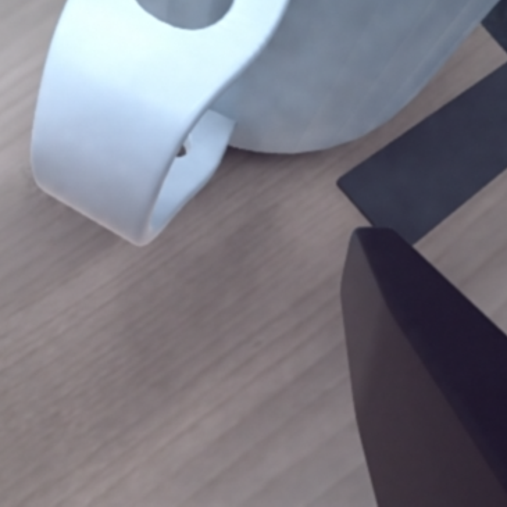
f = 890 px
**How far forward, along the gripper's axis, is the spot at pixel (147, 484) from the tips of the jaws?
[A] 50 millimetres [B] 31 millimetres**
[B] 31 millimetres

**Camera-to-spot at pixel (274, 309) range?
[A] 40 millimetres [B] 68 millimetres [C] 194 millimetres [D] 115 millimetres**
[C] 194 millimetres

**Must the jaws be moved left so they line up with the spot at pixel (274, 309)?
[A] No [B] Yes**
[A] No

